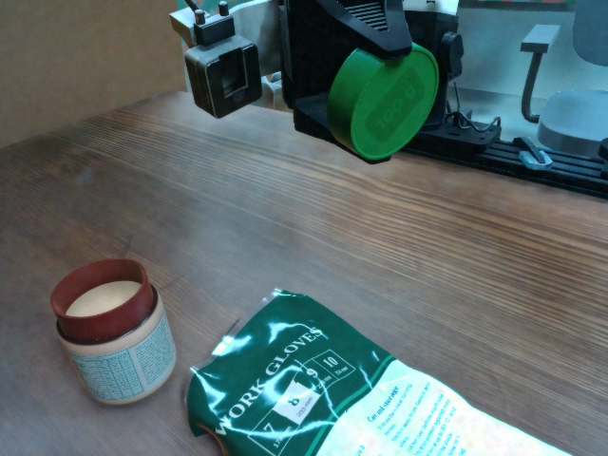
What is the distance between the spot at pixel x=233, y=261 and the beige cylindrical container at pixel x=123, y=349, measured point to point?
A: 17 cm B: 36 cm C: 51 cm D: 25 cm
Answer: A: 17 cm
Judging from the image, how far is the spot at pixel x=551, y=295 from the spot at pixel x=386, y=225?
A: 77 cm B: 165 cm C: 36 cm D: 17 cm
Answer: D: 17 cm
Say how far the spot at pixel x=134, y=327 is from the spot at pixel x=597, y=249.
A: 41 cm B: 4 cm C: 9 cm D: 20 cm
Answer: A: 41 cm
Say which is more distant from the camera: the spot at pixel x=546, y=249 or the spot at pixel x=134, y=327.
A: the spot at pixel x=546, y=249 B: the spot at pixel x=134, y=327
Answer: A: the spot at pixel x=546, y=249
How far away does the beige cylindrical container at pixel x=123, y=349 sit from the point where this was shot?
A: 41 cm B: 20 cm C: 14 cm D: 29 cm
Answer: D: 29 cm
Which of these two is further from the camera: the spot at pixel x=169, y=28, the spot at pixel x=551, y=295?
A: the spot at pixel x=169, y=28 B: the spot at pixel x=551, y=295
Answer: A: the spot at pixel x=169, y=28
